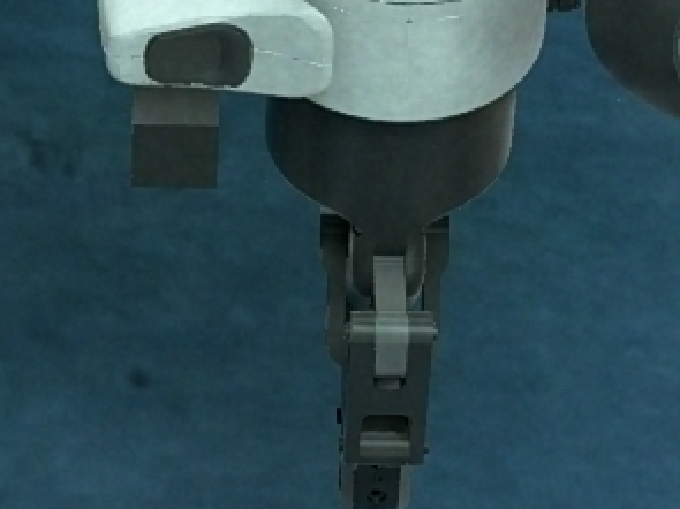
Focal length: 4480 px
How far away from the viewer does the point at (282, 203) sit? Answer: Roughly 1.64 m.
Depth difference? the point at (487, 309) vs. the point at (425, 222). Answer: It's 0.28 m farther away.
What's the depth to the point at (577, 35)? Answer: Roughly 1.72 m from the viewpoint.
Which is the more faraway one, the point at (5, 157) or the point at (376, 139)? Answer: It's the point at (5, 157).
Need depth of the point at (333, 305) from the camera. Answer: 1.37 m or so.
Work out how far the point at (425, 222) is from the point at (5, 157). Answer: approx 0.35 m
